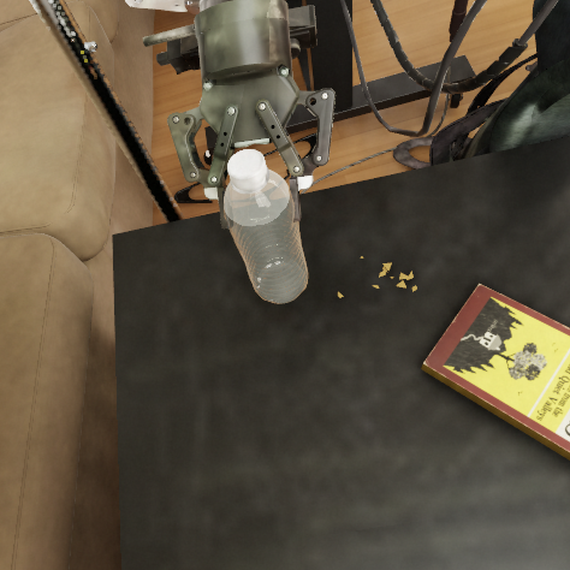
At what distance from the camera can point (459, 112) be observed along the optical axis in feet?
4.05

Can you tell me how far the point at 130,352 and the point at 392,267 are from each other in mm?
323

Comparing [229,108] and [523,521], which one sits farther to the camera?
[523,521]

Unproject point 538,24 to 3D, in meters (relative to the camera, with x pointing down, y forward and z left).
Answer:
(-0.165, 0.332, -0.157)

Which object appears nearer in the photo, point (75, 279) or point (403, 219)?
point (403, 219)

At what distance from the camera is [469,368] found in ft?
1.59

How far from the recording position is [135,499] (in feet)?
1.57

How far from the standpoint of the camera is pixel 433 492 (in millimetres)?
458

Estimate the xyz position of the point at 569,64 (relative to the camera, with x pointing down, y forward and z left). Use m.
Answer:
(-0.210, 0.504, -0.266)

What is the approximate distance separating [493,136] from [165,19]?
1365mm

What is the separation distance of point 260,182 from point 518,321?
300 mm

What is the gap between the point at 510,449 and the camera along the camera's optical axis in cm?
46.8

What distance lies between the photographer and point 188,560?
0.45m

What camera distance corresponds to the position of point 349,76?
1.09 m

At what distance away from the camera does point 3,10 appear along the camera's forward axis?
3.116 feet

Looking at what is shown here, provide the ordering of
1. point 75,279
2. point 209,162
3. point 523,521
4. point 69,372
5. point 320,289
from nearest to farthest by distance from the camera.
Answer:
point 523,521 < point 320,289 < point 69,372 < point 75,279 < point 209,162

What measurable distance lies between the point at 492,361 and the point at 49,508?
511 mm
